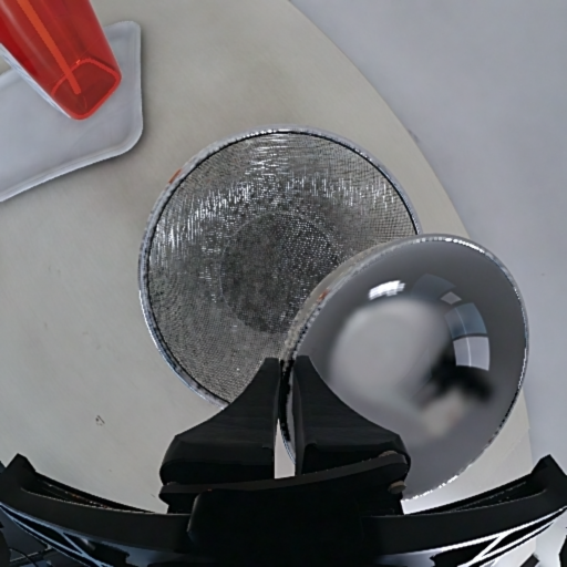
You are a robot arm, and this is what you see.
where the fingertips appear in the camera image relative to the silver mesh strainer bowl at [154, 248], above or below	below
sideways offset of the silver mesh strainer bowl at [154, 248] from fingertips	3.5 inches to the left
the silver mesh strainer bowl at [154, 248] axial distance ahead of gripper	2.9 inches
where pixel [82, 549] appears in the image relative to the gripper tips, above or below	below
